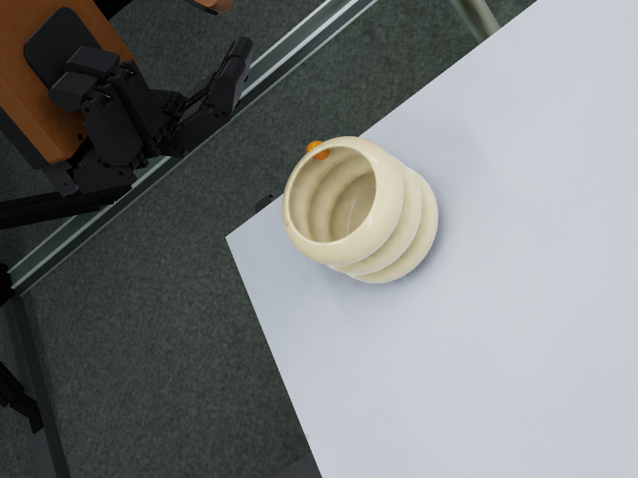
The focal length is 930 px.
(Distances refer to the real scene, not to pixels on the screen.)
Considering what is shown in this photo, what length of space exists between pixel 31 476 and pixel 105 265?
0.44m

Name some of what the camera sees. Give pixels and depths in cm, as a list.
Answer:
- cream ribbed container (378,202): 70.2 cm

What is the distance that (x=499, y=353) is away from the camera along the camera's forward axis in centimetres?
72.6

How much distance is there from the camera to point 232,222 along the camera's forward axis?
1737 millimetres

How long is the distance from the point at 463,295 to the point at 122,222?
4.105 feet

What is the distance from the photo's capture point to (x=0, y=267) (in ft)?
6.43

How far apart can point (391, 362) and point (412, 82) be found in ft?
3.01

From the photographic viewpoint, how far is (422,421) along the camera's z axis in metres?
0.74

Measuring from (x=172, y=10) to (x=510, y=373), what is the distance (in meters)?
1.46

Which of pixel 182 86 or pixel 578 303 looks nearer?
pixel 578 303

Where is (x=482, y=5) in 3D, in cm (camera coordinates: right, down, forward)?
(27.6, -39.5, 156.9)

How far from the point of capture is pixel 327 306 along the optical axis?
82.0 cm

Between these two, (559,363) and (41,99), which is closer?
(41,99)

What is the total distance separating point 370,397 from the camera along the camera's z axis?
775 mm

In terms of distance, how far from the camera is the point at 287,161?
5.593ft

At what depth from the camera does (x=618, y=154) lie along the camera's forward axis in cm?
71.6

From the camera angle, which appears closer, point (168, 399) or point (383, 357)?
point (383, 357)

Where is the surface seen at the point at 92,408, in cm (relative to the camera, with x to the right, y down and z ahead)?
(-43.9, 33.0, 180.3)
